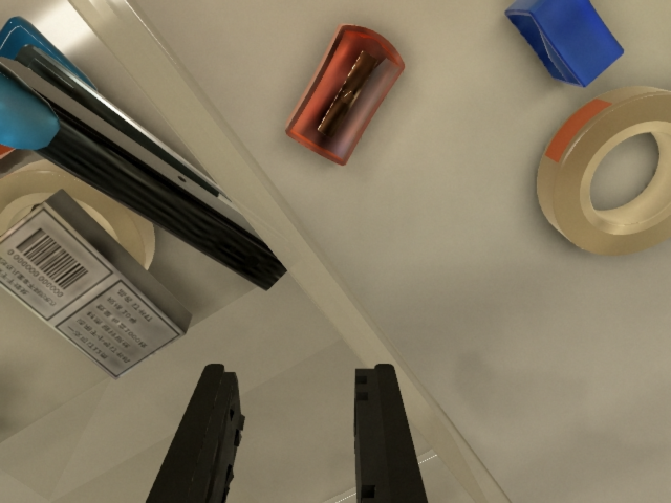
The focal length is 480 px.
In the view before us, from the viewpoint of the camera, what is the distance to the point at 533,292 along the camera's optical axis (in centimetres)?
17.3

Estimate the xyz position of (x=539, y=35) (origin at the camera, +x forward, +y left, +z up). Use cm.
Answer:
(13.3, -5.6, 5.9)

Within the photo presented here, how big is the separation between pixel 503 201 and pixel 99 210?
4.82 inches

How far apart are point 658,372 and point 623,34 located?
0.437ft

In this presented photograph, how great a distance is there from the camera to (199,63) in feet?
0.437

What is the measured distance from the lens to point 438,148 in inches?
5.82

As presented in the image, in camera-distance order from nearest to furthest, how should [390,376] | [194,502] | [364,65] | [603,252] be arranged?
[194,502] → [390,376] → [364,65] → [603,252]

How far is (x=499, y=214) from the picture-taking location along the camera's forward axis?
159mm

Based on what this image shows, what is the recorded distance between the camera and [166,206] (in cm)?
12.4

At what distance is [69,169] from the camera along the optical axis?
4.47 inches

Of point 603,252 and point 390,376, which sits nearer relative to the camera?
point 390,376

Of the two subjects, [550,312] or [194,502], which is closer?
[194,502]

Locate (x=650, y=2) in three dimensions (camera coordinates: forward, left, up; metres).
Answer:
(0.133, -0.086, 0.068)

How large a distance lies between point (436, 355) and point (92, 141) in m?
0.135

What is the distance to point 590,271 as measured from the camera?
0.561ft

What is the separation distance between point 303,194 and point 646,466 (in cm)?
20.2

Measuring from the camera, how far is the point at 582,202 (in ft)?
0.473
